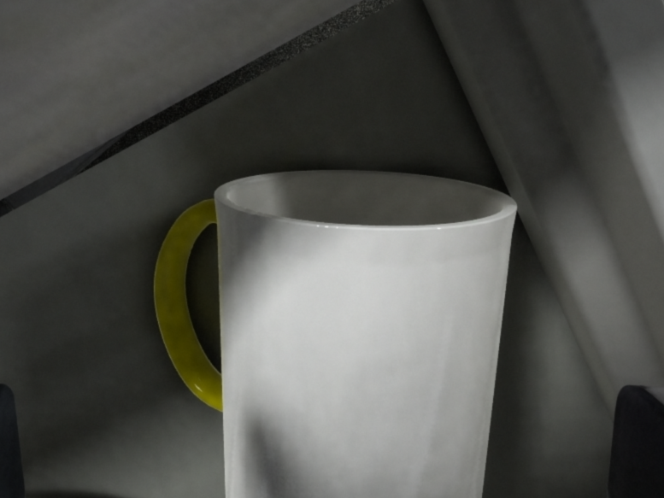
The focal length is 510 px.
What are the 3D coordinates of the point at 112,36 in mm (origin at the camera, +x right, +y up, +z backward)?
(-40, 39, -94)

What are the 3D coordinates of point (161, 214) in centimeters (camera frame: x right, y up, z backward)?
(-6.2, 1.3, -19.1)

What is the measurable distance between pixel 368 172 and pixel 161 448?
143 millimetres

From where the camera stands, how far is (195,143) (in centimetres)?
18.3

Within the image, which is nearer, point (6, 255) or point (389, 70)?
point (389, 70)

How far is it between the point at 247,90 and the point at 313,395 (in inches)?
4.28

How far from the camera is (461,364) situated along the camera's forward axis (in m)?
0.121

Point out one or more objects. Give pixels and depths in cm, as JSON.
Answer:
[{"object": "white mug", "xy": [329, 384], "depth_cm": 11.6}]

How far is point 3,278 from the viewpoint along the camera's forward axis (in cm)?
20.1

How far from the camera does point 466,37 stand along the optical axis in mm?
147

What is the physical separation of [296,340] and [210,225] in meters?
0.089

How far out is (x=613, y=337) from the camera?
0.553ft

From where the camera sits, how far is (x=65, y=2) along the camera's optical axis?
0.236 ft

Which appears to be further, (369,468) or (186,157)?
(186,157)

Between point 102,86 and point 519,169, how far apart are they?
0.121 meters

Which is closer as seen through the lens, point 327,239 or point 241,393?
point 327,239

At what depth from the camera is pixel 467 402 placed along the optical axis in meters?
0.127

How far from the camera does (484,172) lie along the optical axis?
181 millimetres
